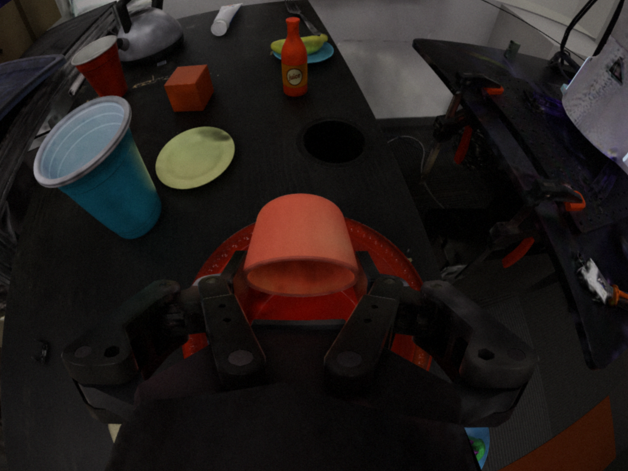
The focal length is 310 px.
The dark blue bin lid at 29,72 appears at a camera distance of 31.7 centimetres.
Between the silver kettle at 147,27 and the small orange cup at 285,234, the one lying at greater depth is the silver kettle.
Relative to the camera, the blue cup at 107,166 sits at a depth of 18.9 centimetres.
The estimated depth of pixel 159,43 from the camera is 42.1 centimetres.
